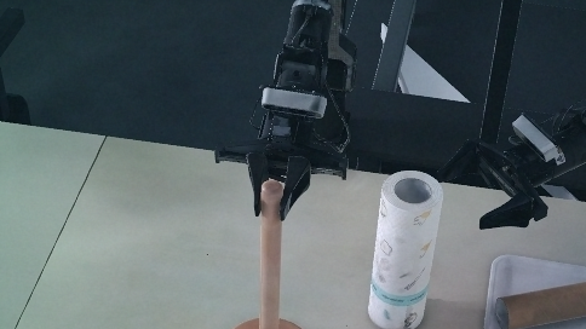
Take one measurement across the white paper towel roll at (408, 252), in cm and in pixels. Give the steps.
True span: about 7.9 cm
Opposite edges: (375, 248), (433, 255)
Apparent span = sqrt((433 - 375)^2 + (255 - 248)^2) = 58 px
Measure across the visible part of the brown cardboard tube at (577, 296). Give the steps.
True span: about 5.0 cm
Opposite edges: (575, 283), (581, 316)
Apparent span = sqrt((581 - 575)^2 + (316 - 283)^2) = 34 px
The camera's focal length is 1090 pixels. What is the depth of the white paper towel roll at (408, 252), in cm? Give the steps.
Depth = focal length * true span / apparent span = 1090 * 7.9 / 58 = 148.5 cm
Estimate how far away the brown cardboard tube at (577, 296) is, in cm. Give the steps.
Depth = focal length * true span / apparent span = 1090 * 5.0 / 34 = 160.3 cm
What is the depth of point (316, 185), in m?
1.805
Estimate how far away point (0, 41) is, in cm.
252.8
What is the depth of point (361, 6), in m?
2.322
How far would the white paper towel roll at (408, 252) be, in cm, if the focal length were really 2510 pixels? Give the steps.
Depth = focal length * true span / apparent span = 2510 * 7.9 / 58 = 341.9 cm
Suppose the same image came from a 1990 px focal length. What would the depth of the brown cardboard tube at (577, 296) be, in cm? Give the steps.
Depth = focal length * true span / apparent span = 1990 * 5.0 / 34 = 292.6 cm
